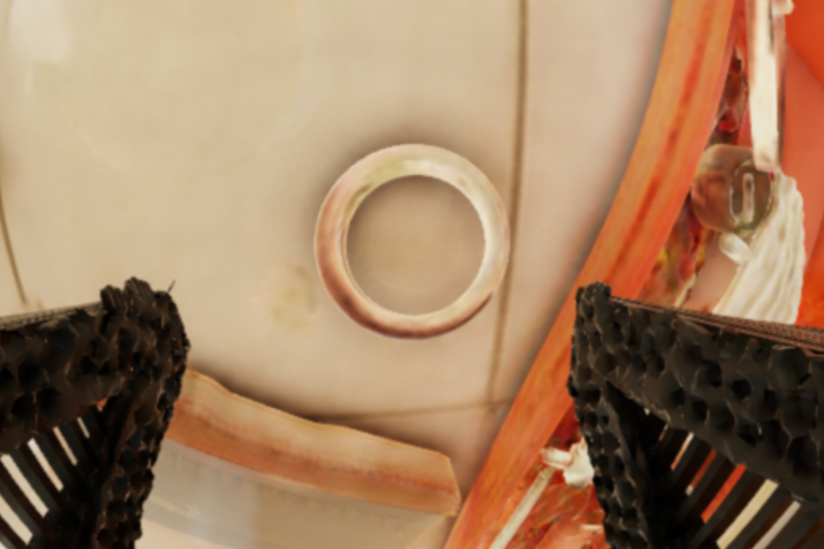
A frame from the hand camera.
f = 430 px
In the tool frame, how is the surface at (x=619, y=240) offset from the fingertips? 8.6 centimeters right, 1.1 centimeters down, 6.7 centimeters forward
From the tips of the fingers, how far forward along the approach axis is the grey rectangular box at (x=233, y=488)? Approximately 3.6 centimeters
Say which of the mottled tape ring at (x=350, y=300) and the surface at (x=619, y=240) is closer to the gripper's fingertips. The mottled tape ring at (x=350, y=300)
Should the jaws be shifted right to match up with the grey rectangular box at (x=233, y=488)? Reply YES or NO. NO
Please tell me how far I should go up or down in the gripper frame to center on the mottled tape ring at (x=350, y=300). 2.0 centimeters down
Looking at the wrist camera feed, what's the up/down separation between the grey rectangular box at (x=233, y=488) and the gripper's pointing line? 10.5 centimeters down
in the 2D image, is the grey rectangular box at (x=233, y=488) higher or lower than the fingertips Lower
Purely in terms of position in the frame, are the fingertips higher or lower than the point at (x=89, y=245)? Lower
